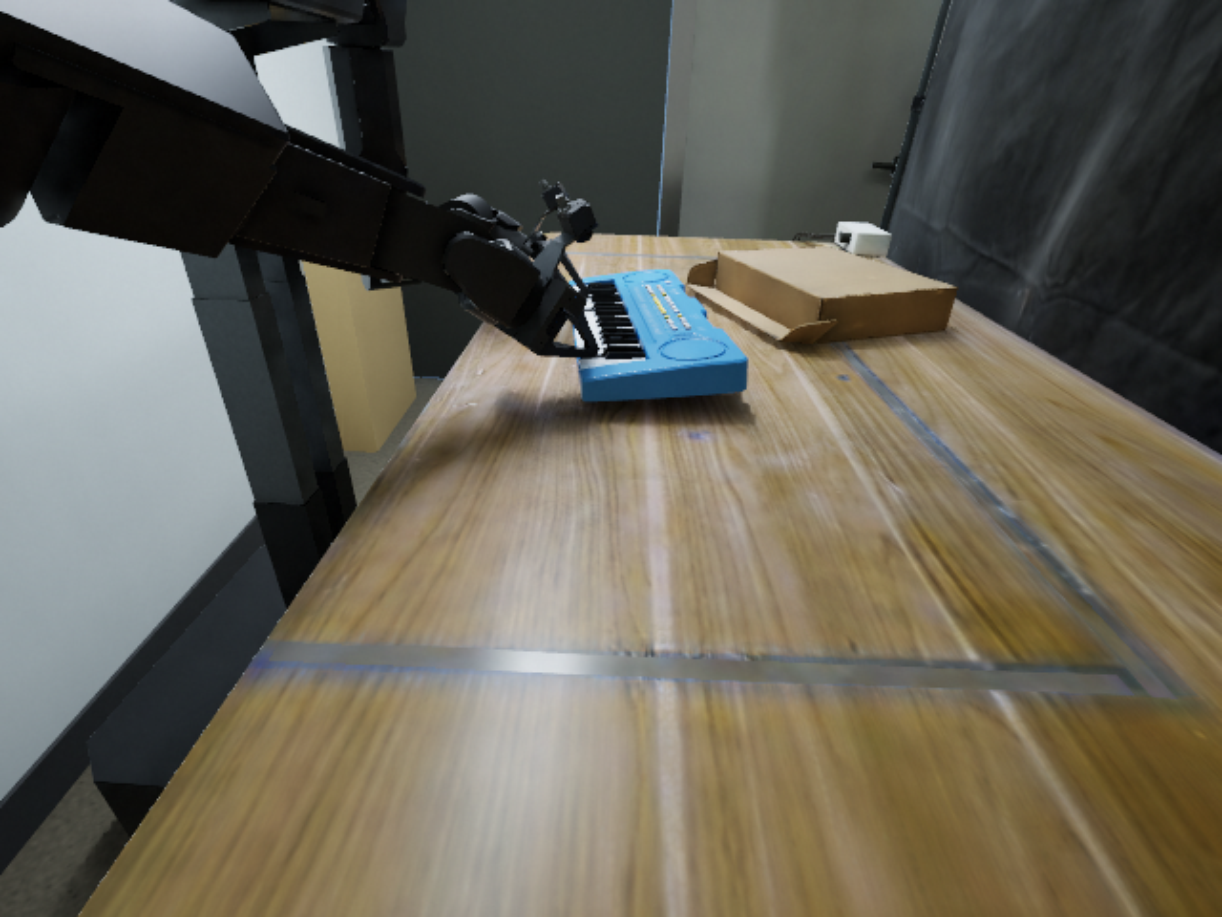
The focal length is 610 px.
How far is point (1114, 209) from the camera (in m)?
0.741
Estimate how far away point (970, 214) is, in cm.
109.7
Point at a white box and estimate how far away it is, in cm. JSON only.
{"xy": [877, 241], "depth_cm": 126.1}
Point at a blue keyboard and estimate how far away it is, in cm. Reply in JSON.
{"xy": [642, 341], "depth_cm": 64.8}
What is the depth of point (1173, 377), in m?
0.651
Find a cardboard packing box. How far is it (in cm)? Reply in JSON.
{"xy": [858, 298], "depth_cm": 77.7}
